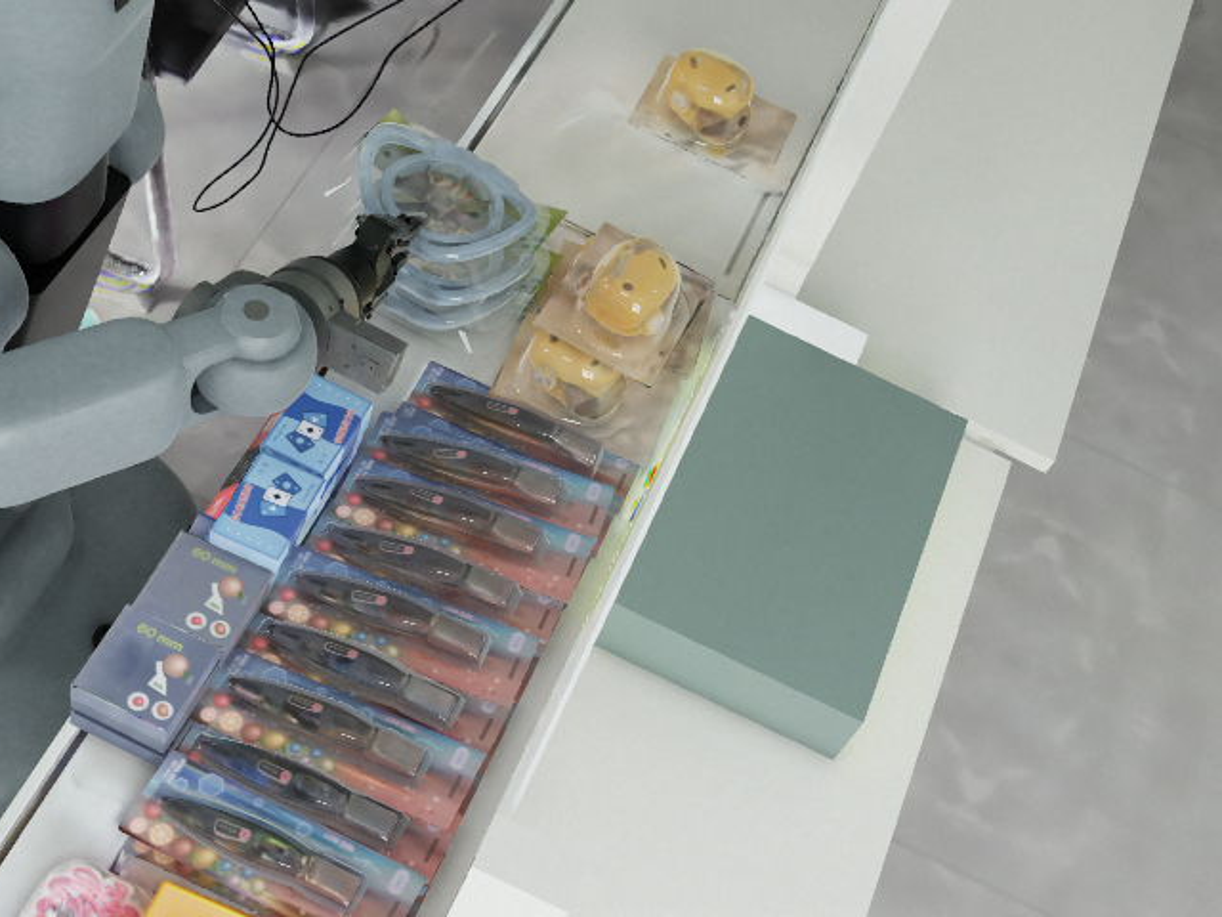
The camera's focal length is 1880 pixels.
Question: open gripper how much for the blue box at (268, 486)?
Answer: Close to 0.06 metres.

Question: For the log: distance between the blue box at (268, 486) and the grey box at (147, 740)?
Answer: Straight line: 0.23 metres.

